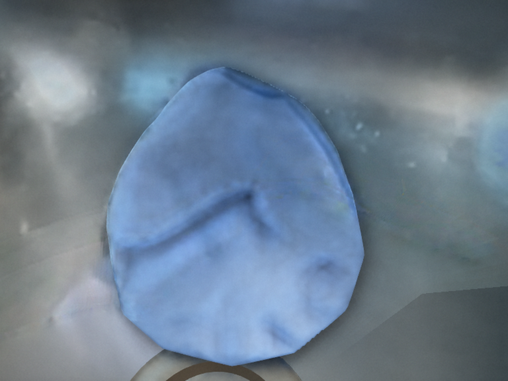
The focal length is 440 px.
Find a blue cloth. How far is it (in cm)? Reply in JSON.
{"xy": [215, 278], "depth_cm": 17.3}
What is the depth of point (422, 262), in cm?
20.0
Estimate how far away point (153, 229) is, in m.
0.177
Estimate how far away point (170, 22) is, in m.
0.241
